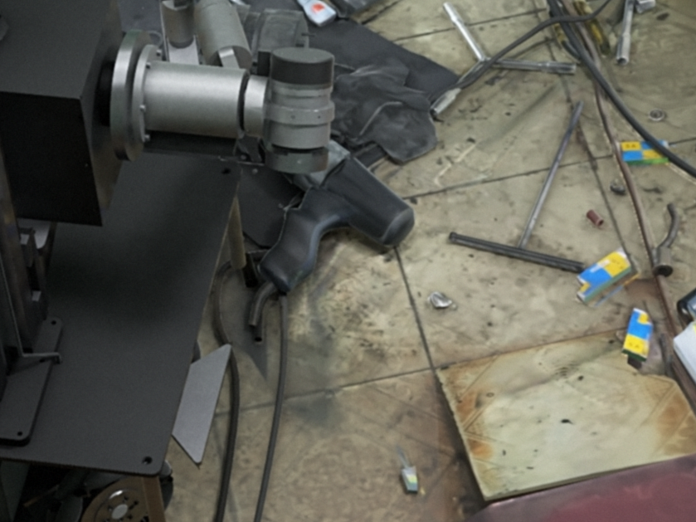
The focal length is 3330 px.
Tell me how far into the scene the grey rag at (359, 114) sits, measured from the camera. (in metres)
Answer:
approximately 4.68 m
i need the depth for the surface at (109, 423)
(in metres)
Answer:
approximately 4.01 m
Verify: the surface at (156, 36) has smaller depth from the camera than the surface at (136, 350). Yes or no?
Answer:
no
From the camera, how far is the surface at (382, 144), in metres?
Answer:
approximately 4.68 m
